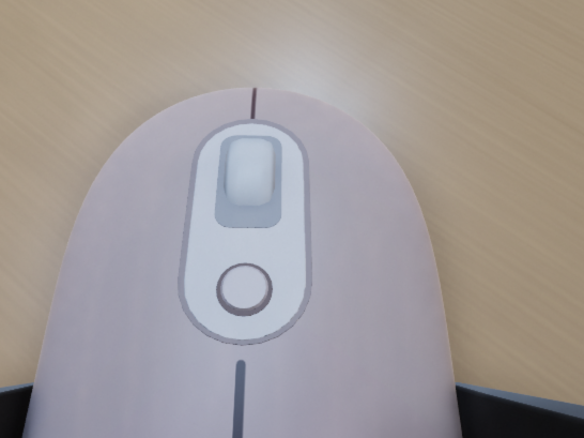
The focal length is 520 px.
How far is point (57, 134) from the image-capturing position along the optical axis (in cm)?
11.8

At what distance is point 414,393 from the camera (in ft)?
0.22

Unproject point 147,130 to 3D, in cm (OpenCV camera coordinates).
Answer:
(-2.5, -1.5, 8.8)

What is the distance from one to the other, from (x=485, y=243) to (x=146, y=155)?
0.07 metres

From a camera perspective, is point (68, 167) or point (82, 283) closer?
point (82, 283)

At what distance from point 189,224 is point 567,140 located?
0.09 meters

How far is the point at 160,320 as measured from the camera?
0.07 m

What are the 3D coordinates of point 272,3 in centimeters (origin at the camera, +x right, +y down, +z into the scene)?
(-0.5, -5.7, 13.8)

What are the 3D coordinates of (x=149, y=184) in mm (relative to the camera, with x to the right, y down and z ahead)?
(-22, -5, 80)

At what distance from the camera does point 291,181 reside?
79mm

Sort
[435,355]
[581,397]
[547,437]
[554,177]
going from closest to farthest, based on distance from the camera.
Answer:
[547,437]
[435,355]
[581,397]
[554,177]

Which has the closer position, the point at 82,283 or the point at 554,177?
the point at 82,283

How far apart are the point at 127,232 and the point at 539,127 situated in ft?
0.32

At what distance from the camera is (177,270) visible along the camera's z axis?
7.1cm

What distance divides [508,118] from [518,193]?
2.0 cm

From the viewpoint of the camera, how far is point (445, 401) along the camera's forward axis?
0.07 meters

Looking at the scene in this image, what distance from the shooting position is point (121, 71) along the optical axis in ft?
0.42

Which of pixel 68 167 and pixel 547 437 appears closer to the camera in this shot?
pixel 547 437

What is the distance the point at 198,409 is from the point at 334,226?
0.103 ft

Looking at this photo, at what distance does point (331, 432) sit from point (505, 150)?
8.5 centimetres

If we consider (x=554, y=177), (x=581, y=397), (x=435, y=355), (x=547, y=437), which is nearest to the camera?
(x=547, y=437)

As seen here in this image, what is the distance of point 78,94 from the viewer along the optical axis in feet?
0.40

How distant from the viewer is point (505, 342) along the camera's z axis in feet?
0.34
